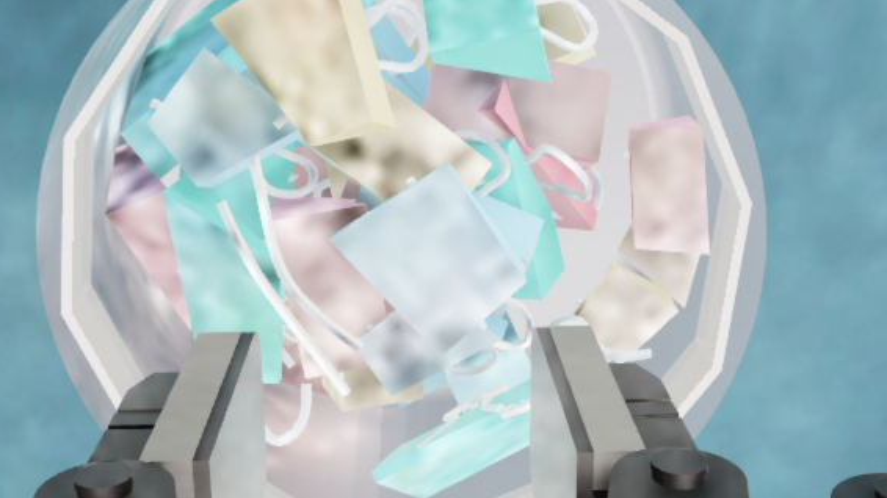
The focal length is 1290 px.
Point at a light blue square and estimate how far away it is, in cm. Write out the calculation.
Position in the image: (477, 271)
Edges: (399, 313), (502, 235)
Size in pixels = √((502 - 399)² + (313 - 235)²) = 129 px
Actual size ≈ 1.9 cm
Distance = focal length · actual size / size in pixels = 1290 · 1.9 / 129 = 19.0 cm
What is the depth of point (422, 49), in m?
0.188
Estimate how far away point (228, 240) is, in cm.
18.9
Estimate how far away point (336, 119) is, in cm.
17.7
